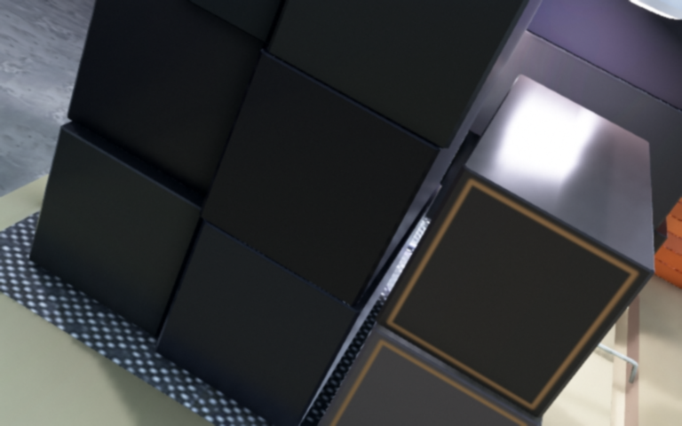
**Question:** How far away does pixel (572, 31) sit from the point where this was shot? Give it in cm. Tell me briefly.
**Answer:** Maybe 57.7 centimeters.

**Question:** From the camera's viewpoint, is pixel (418, 274) closer in than the mesh mat near (91, 317)? Answer yes or no.
**Answer:** Yes

**Question:** Is it pixel (464, 216) or pixel (109, 121) that's closer to the camera? Tell me briefly.
**Answer:** That's pixel (464, 216).

**Question:** Compared with pixel (299, 30), is pixel (55, 382) farther from the camera? Answer yes or no.
**Answer:** Yes

**Question:** Depth of pixel (36, 385) from the viewer? Give it in cm. Tell me briefly.
**Answer:** Depth: 37.8 centimeters.

**Question:** In three-dimensional space, how far apart are pixel (55, 382) and the mesh mat near (91, 317)? Give it in cm. Tell me briefly.
**Answer:** ~5.1 centimeters

**Question:** From pixel (36, 385), how far is pixel (464, 216)? Give it in cm. Tell me briefly.
**Answer:** ~22.5 centimeters

